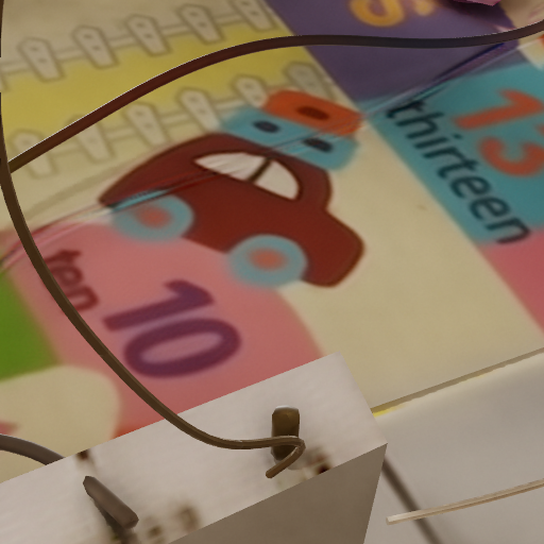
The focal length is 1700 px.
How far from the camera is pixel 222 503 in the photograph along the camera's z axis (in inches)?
22.90

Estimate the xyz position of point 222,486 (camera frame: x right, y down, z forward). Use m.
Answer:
(-0.017, 0.074, 0.586)

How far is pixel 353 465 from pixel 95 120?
30.3 centimetres

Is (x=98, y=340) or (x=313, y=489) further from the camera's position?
(x=313, y=489)

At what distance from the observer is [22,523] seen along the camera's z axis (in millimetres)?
562

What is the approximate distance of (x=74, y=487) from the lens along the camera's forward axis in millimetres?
574

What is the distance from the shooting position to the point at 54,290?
429 mm

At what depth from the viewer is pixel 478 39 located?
37.82 inches

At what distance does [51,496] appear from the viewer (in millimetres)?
570

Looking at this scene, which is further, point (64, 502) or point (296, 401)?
point (296, 401)

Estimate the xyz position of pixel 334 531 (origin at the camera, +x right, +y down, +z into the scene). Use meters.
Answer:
(0.023, 0.096, 0.631)

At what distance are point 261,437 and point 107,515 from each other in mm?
64

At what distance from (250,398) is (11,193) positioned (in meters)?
0.223

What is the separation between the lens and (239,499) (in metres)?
0.584

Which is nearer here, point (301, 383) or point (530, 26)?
point (301, 383)

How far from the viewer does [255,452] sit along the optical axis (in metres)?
0.596

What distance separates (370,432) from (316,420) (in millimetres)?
20
